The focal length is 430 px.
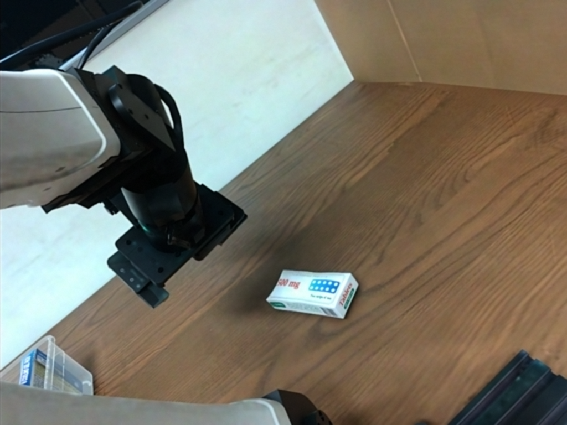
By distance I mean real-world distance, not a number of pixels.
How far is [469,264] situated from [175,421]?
401 millimetres

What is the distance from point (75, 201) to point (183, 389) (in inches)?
15.03

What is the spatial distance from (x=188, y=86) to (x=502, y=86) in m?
0.594

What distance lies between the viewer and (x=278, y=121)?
3.321ft

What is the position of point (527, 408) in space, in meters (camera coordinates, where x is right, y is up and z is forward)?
(0.189, -0.152, 0.333)

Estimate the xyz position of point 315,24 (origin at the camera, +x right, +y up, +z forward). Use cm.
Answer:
(7.2, 42.8, 97.6)

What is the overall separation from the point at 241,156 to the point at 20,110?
819mm

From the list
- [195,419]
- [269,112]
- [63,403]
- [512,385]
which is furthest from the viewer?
[269,112]

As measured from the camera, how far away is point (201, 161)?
965 mm

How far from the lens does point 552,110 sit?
0.593 meters

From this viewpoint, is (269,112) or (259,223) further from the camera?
(269,112)

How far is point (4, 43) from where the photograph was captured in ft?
2.565

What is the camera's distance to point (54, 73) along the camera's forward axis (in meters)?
0.223

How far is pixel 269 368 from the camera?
52.5cm

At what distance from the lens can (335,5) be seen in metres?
0.901

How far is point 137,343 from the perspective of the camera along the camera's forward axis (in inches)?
28.26

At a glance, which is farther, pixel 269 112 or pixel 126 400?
pixel 269 112
